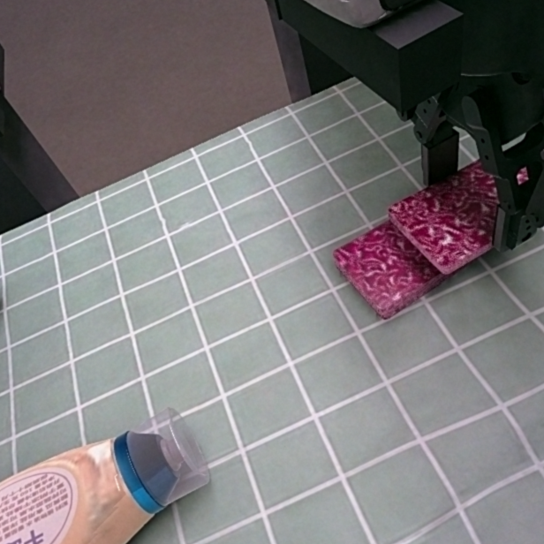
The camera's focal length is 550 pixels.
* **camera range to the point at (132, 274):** 0.430 m
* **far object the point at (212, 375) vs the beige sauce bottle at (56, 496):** the point at (212, 375)
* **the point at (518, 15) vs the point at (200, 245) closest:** the point at (518, 15)
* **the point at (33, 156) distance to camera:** 0.715 m
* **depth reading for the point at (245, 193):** 0.451 m
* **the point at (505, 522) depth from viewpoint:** 0.271 m
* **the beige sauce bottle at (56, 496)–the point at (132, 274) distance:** 0.184 m
